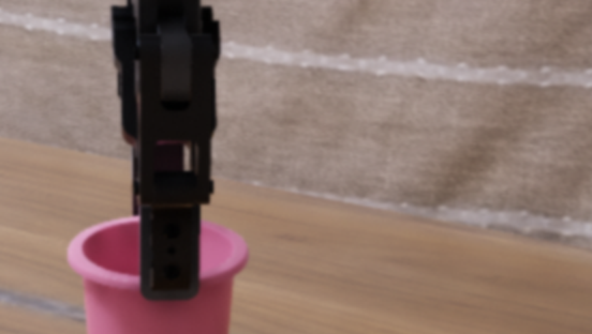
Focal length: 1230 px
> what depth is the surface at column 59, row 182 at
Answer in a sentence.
In camera coordinates, the surface at column 59, row 182 has a depth of 93.7 cm.
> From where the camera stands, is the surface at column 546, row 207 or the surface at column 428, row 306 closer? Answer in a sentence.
Measured from the camera, the closer of the surface at column 546, row 207 and the surface at column 428, row 306 is the surface at column 428, row 306.
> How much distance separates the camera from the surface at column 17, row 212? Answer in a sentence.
The estimated depth of the surface at column 17, row 212 from the camera is 87.3 cm.
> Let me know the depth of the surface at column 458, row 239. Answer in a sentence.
From the viewpoint of this photo, the surface at column 458, row 239 is 88.0 cm away.
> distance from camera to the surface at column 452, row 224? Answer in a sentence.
The surface at column 452, row 224 appears at a camera distance of 90.8 cm.
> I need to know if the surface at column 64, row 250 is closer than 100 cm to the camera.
yes
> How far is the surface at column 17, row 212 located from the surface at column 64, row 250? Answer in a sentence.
From the surface at column 17, row 212 to the surface at column 64, row 250 it is 7.7 cm.
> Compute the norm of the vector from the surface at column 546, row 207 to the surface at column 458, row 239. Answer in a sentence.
Between the surface at column 546, row 207 and the surface at column 458, row 239, the distance is 7.1 cm.
